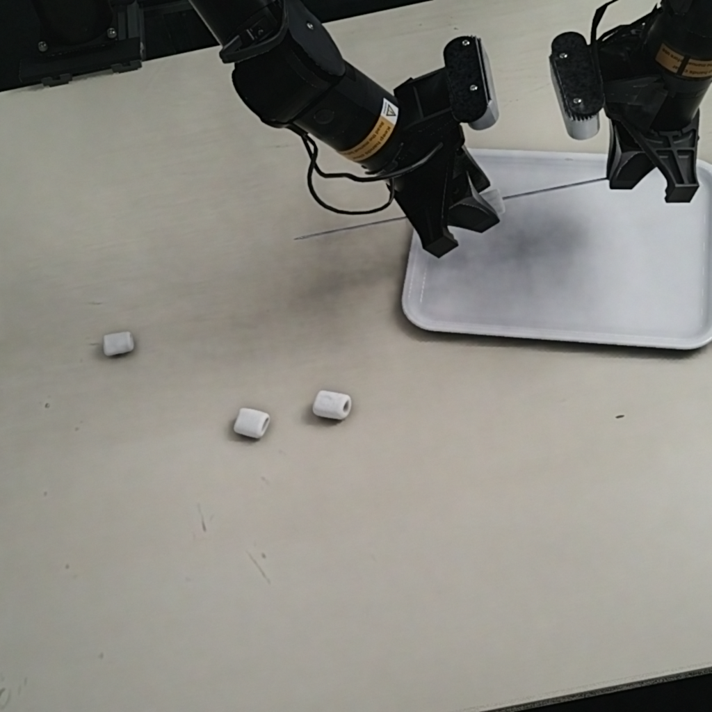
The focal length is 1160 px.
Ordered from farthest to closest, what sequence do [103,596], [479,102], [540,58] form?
[540,58]
[103,596]
[479,102]

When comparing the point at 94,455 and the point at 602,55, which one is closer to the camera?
the point at 602,55

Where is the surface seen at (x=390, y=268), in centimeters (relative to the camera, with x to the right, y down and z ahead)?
(3.0, -7.6, 101.0)

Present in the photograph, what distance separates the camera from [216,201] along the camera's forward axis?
1074 millimetres

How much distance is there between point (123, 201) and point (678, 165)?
1.678 ft

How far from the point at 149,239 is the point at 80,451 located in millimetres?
216

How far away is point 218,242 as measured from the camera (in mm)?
1050

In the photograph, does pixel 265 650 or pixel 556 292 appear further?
pixel 556 292

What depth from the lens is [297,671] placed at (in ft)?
2.754

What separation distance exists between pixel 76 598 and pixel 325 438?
228 millimetres

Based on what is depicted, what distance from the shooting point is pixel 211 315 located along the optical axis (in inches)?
39.74

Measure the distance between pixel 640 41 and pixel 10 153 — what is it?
0.626 m

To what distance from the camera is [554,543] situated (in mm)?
863

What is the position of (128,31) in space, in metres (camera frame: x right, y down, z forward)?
(-0.232, -0.331, 1.189)

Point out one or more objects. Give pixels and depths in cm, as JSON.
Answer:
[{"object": "small white hollow cylinder", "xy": [122, 345], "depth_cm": 98.9}]

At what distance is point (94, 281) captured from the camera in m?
1.045

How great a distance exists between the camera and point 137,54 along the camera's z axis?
116.2 centimetres

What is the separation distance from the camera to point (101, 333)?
1015mm
